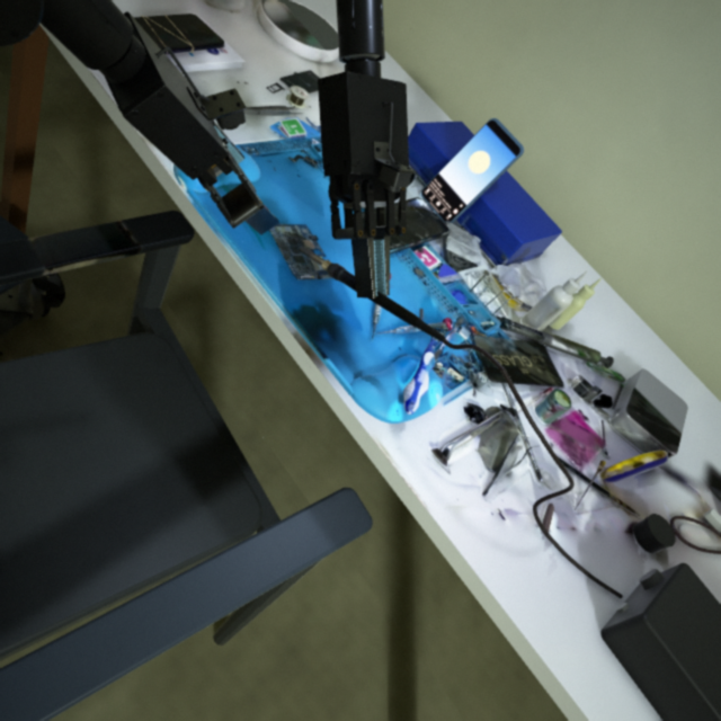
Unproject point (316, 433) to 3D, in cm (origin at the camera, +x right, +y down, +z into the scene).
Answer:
(-11.0, 17.9, 158.1)

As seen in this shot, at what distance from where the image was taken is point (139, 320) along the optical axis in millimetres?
1064

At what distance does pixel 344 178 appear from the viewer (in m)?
0.638

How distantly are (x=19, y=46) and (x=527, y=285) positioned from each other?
0.977 metres

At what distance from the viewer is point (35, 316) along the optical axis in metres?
1.355

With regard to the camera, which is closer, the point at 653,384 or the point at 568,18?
the point at 653,384

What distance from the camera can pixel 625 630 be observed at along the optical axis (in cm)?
64.9

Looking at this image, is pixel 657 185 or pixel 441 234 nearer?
pixel 441 234

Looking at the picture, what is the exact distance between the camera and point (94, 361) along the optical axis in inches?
36.64

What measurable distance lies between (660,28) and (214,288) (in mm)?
1158

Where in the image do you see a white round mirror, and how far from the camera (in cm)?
[308,37], 114.4 cm

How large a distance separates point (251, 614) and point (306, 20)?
1050mm

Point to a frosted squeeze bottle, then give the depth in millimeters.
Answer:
(550, 301), 904 millimeters

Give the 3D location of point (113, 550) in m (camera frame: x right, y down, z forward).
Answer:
(-0.304, 0.234, 0.789)

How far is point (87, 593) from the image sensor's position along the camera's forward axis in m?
0.748

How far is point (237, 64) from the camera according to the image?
100.5 centimetres

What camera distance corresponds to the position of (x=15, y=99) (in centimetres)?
120.9

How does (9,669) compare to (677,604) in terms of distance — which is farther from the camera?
(677,604)

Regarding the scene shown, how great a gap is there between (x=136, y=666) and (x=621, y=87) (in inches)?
43.10

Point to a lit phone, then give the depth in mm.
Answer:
(451, 199), 1010 mm
